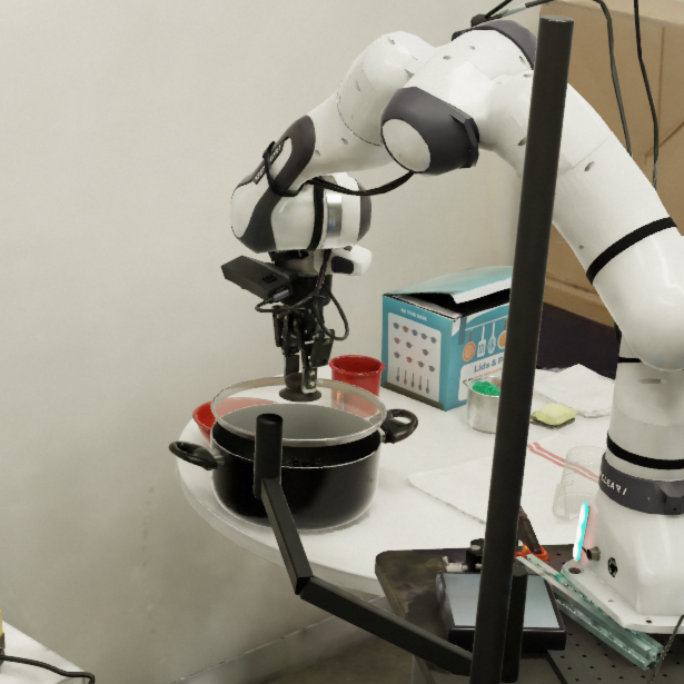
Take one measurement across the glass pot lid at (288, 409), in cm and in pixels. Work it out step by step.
True size ≈ 24.7 cm
Edge pixels: (211, 409), (387, 409)
Size in the image = 387 - 211 = 176 px
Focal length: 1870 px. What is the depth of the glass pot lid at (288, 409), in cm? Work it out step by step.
Distance = focal length · true size / size in the image = 1870 · 24.7 / 176 = 262.4 cm
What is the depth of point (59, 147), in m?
2.95
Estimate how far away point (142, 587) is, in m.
3.39
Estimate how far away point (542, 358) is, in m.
3.71
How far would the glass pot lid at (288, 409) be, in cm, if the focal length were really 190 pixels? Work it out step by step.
Distance = focal length · true size / size in the image = 190 · 24.7 / 176 = 26.7 cm
